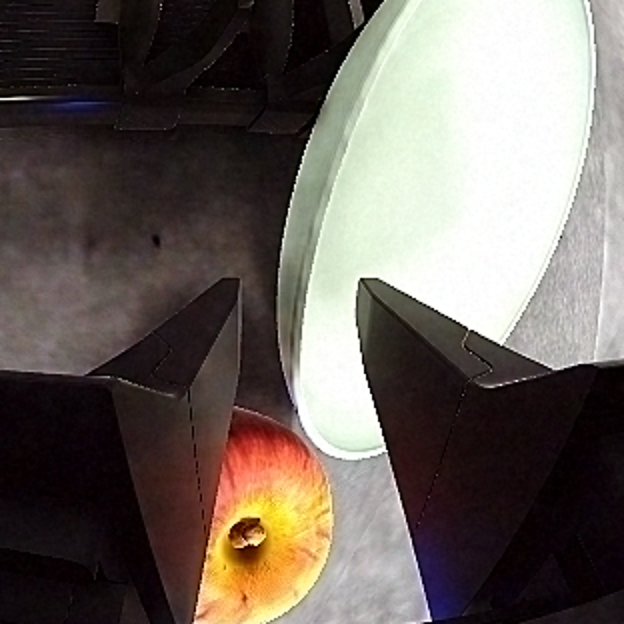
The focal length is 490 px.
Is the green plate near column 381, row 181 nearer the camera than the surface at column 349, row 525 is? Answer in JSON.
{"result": true}
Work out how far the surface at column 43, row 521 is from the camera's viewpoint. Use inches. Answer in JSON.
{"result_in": 1.5}
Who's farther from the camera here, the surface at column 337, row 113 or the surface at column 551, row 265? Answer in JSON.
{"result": "surface at column 551, row 265"}
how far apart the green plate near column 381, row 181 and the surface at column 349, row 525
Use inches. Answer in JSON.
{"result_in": 5.9}
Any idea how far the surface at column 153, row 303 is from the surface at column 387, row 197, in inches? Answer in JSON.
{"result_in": 3.6}
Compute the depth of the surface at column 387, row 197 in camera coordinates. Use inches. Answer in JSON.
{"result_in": 5.7}
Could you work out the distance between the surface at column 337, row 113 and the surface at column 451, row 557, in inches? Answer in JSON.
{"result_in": 3.1}
